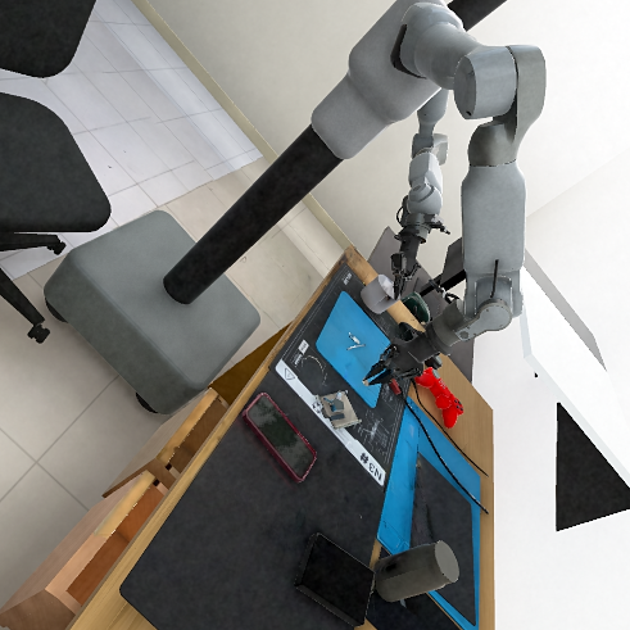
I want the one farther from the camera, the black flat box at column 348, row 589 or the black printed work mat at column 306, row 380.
the black printed work mat
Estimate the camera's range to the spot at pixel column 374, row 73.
46.2 inches
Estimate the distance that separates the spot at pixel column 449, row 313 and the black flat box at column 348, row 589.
19.8 inches
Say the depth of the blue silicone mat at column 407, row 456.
44.9 inches
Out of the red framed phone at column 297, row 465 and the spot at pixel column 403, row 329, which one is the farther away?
the spot at pixel column 403, row 329
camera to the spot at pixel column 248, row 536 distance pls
27.8 inches
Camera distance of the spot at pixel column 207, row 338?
67.9 inches
